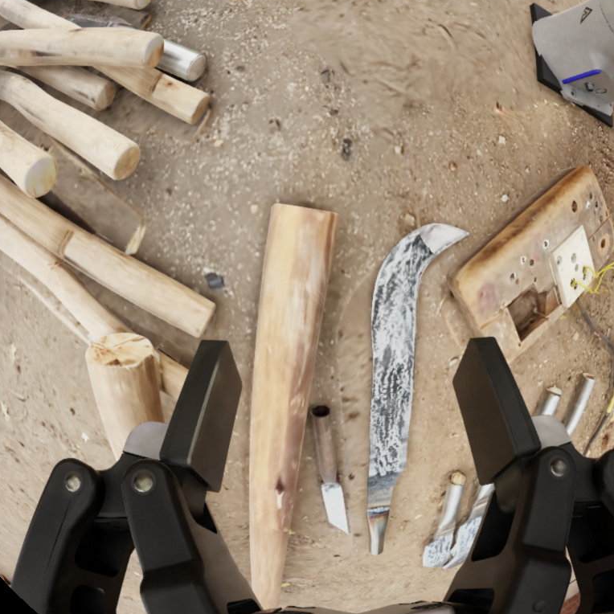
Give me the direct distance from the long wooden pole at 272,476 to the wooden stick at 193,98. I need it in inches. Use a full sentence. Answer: As the crow flies, the long wooden pole at 272,476 to the wooden stick at 193,98 is 16.8 in.
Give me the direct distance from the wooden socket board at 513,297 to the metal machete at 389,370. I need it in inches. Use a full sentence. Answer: As the crow flies, the wooden socket board at 513,297 to the metal machete at 389,370 is 7.2 in.
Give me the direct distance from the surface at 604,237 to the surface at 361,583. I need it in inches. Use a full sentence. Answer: As the crow flies, the surface at 604,237 to the surface at 361,583 is 35.8 in.
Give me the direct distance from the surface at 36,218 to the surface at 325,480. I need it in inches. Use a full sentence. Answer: As the crow flies, the surface at 36,218 to the surface at 325,480 is 20.1 in.
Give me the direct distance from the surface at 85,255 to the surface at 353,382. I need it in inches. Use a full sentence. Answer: As the crow flies, the surface at 85,255 to the surface at 353,382 is 13.7 in.
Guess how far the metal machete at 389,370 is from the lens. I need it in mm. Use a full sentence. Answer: Looking through the camera, the metal machete at 389,370 is about 381 mm away.
